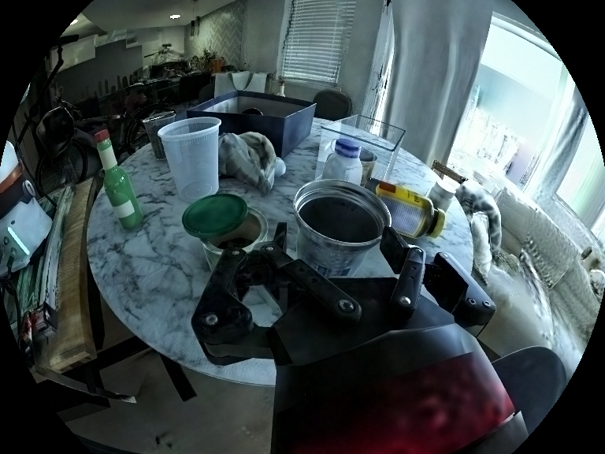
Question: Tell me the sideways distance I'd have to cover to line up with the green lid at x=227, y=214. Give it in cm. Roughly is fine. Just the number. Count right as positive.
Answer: -12

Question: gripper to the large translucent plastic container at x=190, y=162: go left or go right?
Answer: left

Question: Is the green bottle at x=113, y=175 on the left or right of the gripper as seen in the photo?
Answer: left

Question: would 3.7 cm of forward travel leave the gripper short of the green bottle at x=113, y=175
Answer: yes

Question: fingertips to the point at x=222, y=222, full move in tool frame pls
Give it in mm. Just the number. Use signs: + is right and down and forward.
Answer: -117, 20, 60

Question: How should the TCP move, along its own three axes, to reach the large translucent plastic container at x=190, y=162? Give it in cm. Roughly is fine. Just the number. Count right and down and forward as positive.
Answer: -21, -4, 17

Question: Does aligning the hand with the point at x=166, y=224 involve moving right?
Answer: no

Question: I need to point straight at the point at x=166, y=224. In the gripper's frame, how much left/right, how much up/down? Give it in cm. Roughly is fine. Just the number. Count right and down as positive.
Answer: -26, 5

